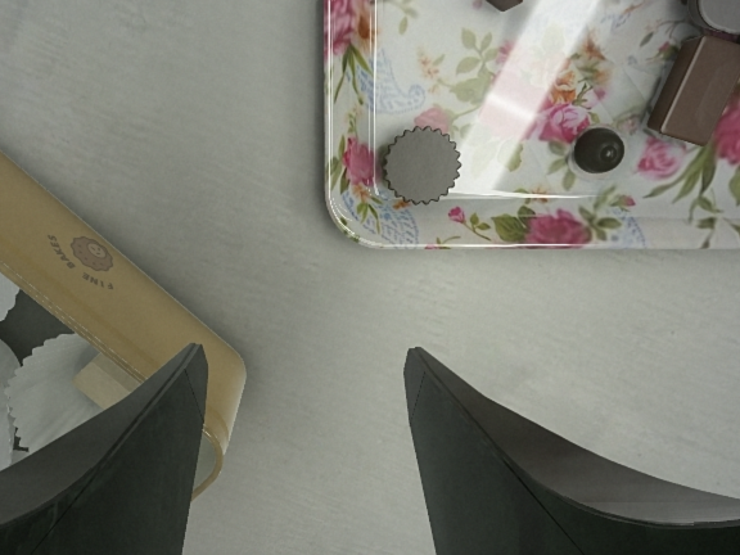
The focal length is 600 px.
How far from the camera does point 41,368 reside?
23.2cm

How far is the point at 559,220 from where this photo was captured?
0.791 feet

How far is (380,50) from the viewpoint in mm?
222

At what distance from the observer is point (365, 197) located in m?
0.236

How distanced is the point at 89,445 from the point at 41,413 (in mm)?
186

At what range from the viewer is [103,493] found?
7.7 cm

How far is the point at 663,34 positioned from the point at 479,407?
0.624 ft

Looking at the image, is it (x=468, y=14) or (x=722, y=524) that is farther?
(x=468, y=14)

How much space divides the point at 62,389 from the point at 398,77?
191 millimetres

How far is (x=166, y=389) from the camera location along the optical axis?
106mm

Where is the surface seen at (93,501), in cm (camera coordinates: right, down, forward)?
(-3.5, 2.9, 7.4)

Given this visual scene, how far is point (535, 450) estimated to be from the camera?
83 mm

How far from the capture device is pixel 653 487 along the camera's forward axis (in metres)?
0.068

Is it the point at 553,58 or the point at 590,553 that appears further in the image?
the point at 553,58

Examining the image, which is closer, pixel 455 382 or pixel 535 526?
pixel 535 526

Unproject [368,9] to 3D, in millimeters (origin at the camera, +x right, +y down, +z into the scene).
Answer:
(-1, -96, 216)
